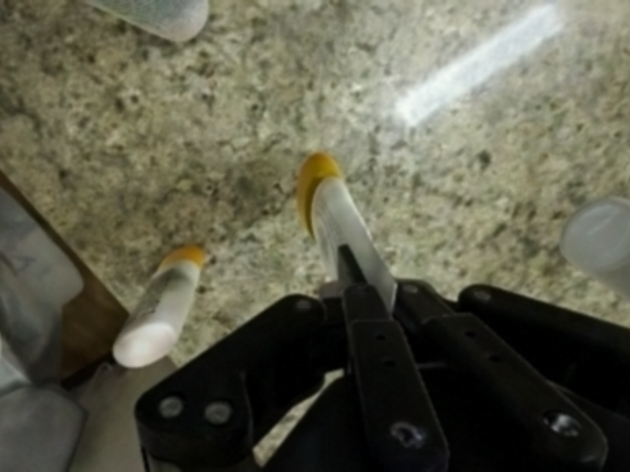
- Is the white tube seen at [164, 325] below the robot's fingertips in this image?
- Yes.
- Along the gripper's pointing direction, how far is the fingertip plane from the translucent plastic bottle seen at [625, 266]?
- Looks like 3.3 inches.
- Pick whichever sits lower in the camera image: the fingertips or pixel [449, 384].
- In the camera image, pixel [449, 384] appears lower than the fingertips.
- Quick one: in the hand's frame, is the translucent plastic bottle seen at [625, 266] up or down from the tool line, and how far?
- Move 1.6 inches down.
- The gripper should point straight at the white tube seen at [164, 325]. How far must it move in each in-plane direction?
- Shift 3.5 inches left and 2.2 inches down.
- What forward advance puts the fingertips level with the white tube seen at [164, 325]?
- Still 1.8 inches.
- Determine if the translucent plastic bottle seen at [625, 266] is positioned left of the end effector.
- No
